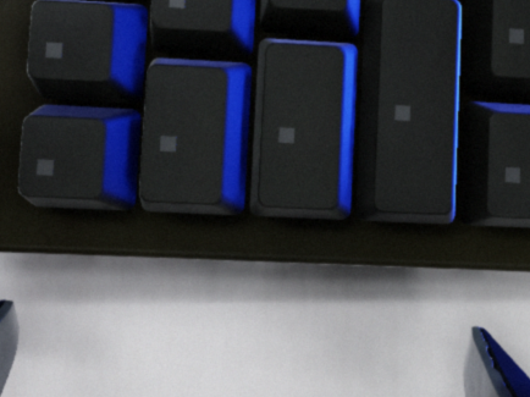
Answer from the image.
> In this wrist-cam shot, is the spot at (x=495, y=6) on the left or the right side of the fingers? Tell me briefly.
Easy: right.
